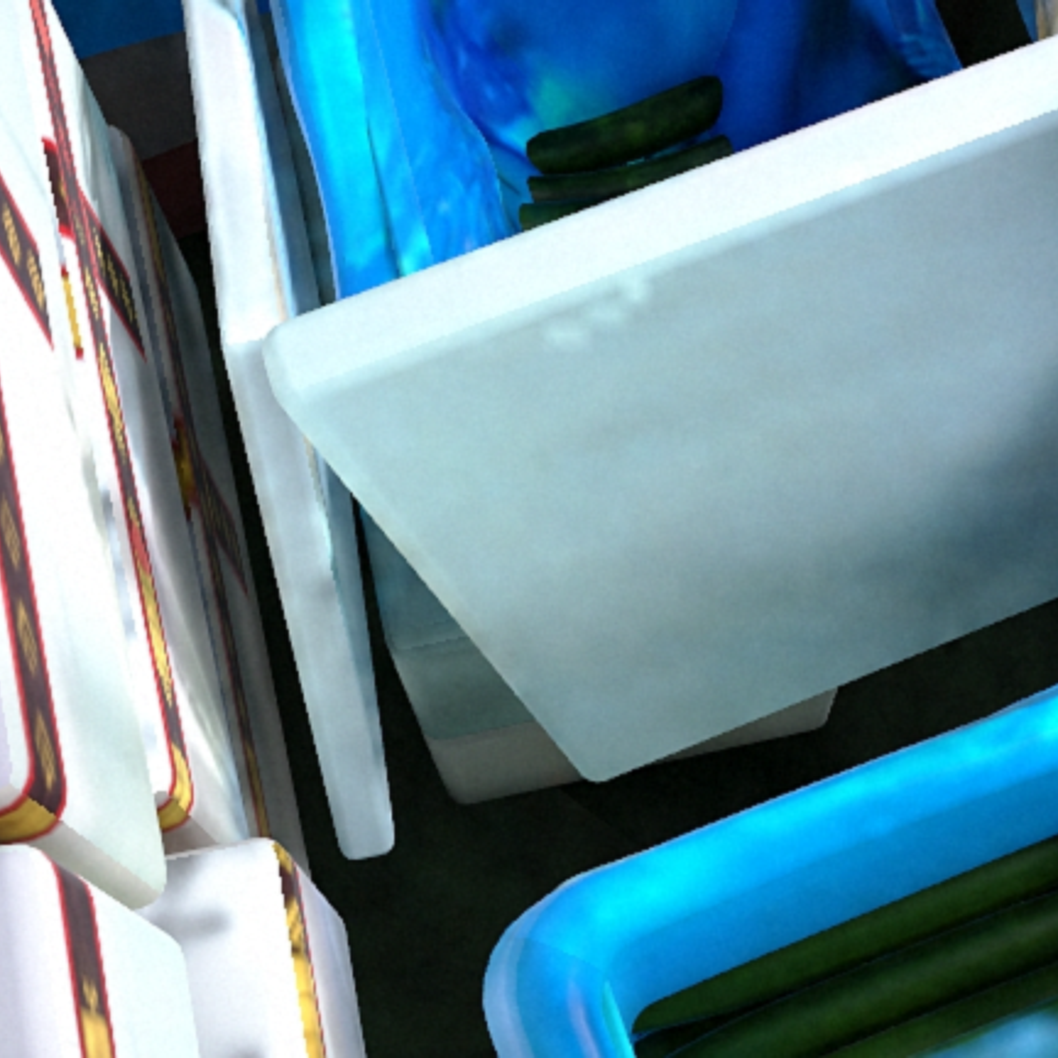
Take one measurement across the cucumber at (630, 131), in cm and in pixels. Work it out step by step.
Actual span ≈ 12.1 cm
Opposite edges: (534, 165), (722, 100)
Span in the image = √((722 − 534)² + (165 − 100)²) = 199 px
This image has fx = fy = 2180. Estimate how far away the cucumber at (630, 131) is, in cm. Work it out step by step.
Depth = focal length × actual span ÷ span in the image = 2180 × 12.1 ÷ 199 = 132.6 cm
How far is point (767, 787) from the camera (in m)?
1.729
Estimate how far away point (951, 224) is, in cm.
89.7
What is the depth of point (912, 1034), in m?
1.020
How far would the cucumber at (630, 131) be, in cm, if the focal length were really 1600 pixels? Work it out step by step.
Depth = focal length × actual span ÷ span in the image = 1600 × 12.1 ÷ 199 = 97.3 cm
